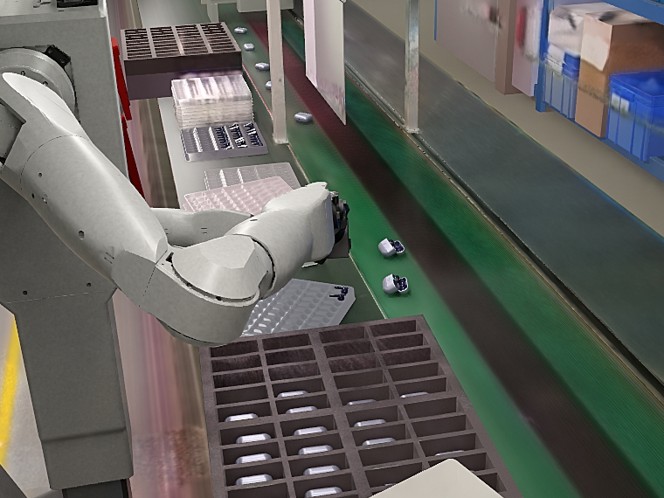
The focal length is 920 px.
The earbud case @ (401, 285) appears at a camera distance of 206 cm.
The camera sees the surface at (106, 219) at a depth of 109 cm.
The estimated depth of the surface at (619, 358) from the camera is 180 cm.
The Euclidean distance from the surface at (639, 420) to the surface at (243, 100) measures 191 cm.
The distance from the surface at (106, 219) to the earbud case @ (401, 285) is 107 cm.
